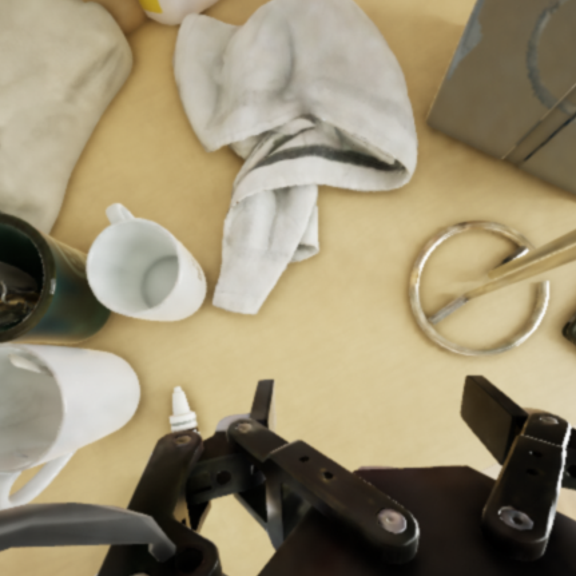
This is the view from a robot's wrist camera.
> How far does the camera sit from the spot at pixel (116, 66)?
16.0in
> Is the tall white mug at (19, 408) at less than 30in from the camera? Return a boolean.
true
> Now find how far the spot at pixel (521, 56) is from the tall white mug at (19, 408).
18.7in
> Seen from the camera, which is farther off, the spot at pixel (199, 333) or the spot at pixel (468, 412)?
the spot at pixel (199, 333)
> How far is the spot at pixel (116, 66) to the spot at pixel (569, 159)?
17.2in
> Let me know the depth of the spot at pixel (476, 281).
13.8in
